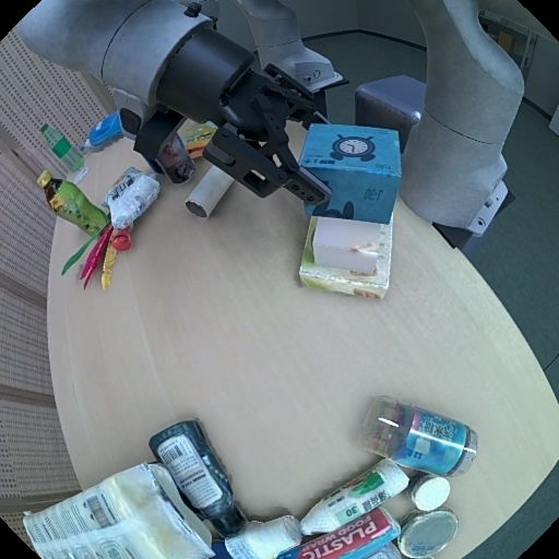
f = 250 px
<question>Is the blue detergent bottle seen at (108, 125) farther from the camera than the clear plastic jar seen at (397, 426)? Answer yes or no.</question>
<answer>Yes.</answer>
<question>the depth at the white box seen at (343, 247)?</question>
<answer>It's 22.4 centimeters away.</answer>
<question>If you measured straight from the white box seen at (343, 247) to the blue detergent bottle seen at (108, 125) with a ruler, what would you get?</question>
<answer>Somewhere around 90.1 centimeters.</answer>
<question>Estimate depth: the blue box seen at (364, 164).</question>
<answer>17.7 centimeters.</answer>
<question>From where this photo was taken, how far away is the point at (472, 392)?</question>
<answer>Close to 20.7 centimeters.</answer>
